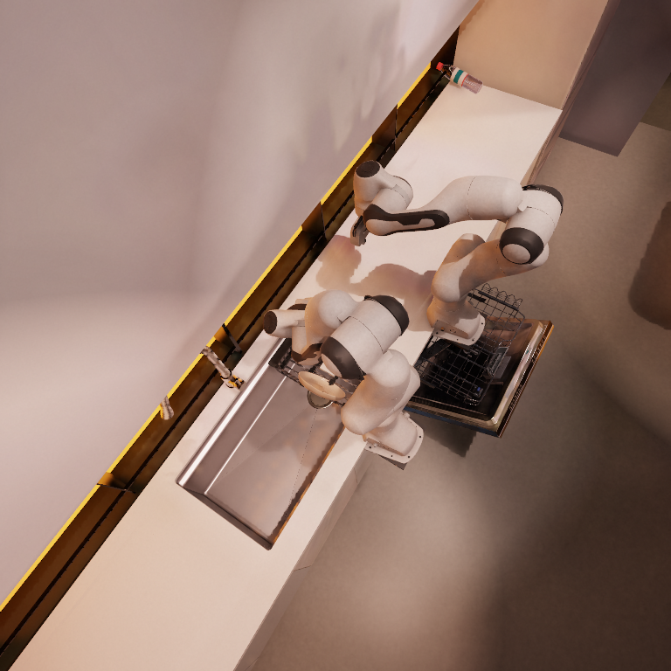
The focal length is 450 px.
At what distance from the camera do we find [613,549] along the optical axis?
2.087 metres

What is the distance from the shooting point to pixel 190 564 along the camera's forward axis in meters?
1.408

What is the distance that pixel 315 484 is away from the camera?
1.485m

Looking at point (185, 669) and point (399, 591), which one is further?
point (399, 591)

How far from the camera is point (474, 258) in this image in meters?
1.302

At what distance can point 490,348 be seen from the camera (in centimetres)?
210.9

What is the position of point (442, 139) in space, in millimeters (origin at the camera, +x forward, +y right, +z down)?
(2108, 502, -920)

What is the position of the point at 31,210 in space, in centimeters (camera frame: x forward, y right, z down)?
(48.2, -32.5, -13.3)

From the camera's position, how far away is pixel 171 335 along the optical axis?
0.799m

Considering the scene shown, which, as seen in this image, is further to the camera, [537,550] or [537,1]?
[537,550]

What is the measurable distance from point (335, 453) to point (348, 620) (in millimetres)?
1034

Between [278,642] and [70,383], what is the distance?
6.257 ft

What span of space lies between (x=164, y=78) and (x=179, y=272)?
28.8 cm

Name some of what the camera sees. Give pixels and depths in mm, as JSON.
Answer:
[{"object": "bottle", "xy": [453, 76], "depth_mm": 2205}, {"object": "dishwasher rack", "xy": [426, 356], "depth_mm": 1983}, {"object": "sink faucet", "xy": [239, 383], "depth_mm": 1562}, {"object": "dish rack", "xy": [280, 356], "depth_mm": 1726}]

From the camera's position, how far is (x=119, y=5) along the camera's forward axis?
461mm

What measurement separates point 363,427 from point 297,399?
695 mm

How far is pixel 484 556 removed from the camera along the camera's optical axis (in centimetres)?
211.2

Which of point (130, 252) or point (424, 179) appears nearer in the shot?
point (130, 252)
